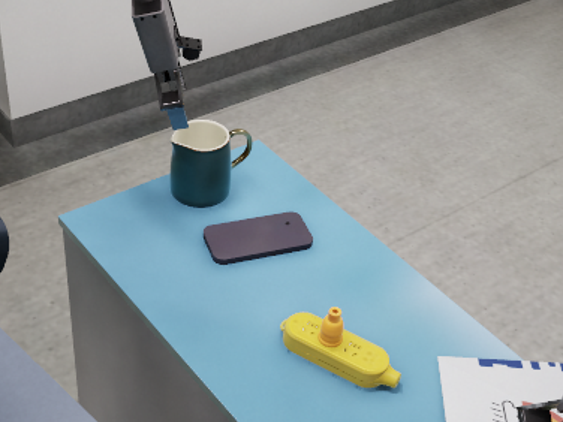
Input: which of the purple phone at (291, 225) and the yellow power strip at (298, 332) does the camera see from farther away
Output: The purple phone
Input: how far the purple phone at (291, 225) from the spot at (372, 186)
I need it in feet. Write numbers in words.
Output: Five feet
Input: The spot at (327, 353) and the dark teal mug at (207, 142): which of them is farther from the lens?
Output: The dark teal mug at (207, 142)
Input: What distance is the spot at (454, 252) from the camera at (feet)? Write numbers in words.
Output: Nine feet
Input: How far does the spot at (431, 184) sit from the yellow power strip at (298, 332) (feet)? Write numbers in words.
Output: Six feet
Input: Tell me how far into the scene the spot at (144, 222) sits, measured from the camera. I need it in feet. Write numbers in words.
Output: Five feet
